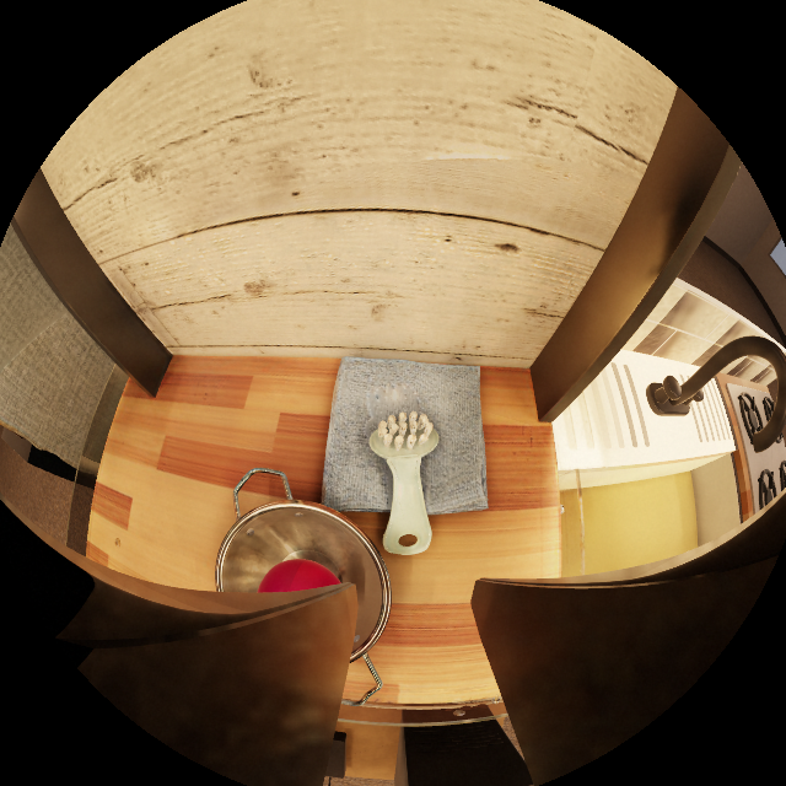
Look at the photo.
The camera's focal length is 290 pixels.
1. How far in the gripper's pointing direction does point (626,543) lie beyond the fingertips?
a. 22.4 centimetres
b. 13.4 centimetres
b
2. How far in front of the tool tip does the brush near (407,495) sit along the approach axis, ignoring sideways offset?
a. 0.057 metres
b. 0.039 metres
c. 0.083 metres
c
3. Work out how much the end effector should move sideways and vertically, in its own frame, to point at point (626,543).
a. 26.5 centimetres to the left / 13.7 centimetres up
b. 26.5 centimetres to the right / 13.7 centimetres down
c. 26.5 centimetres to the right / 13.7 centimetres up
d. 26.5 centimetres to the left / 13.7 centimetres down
b
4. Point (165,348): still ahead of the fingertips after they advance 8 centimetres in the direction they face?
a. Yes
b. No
a
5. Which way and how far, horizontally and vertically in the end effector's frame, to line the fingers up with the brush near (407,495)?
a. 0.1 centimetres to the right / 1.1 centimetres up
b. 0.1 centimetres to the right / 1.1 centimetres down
b
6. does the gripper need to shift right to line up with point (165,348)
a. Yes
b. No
b
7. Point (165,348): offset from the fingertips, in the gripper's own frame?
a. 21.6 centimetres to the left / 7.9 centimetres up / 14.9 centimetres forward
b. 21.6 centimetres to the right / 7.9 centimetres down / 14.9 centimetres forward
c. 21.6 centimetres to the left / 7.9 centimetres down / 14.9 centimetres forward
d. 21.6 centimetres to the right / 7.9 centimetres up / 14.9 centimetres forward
a
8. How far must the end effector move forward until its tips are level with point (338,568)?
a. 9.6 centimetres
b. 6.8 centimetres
b
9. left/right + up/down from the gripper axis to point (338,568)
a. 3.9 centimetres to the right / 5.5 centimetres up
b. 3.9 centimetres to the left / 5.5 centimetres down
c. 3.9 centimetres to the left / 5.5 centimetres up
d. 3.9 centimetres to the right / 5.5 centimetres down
b
